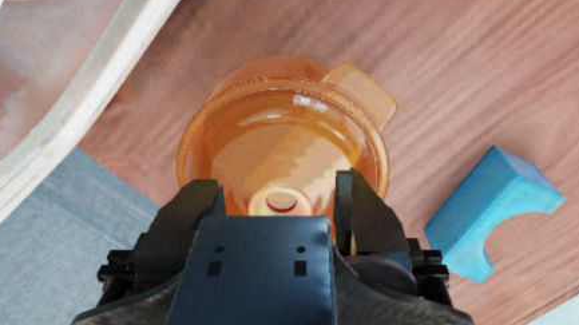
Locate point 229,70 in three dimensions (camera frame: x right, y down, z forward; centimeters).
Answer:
(-2.7, -4.2, 19.5)

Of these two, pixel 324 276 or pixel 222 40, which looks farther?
pixel 222 40

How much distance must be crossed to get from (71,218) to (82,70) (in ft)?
0.57

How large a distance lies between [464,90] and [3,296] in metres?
0.27

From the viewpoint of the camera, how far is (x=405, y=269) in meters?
0.11

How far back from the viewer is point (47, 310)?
253mm

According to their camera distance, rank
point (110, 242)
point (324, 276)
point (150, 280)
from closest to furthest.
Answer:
point (324, 276), point (150, 280), point (110, 242)

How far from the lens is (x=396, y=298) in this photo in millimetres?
101

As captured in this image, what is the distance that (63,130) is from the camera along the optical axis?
0.16 m

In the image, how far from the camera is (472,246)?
205 millimetres

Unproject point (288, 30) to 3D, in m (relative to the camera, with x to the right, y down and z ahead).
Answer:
(0.000, -0.058, 0.185)

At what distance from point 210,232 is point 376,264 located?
0.04 m

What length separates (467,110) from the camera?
0.659 ft

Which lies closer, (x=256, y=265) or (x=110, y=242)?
(x=256, y=265)

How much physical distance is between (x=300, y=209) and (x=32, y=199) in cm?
21.0

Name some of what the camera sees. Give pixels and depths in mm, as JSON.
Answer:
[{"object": "orange clear container", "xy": [384, 103], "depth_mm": 160}, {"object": "blue arch block", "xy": [492, 190], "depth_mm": 195}]

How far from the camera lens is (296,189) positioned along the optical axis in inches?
6.04

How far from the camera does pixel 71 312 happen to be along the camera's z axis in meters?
0.26
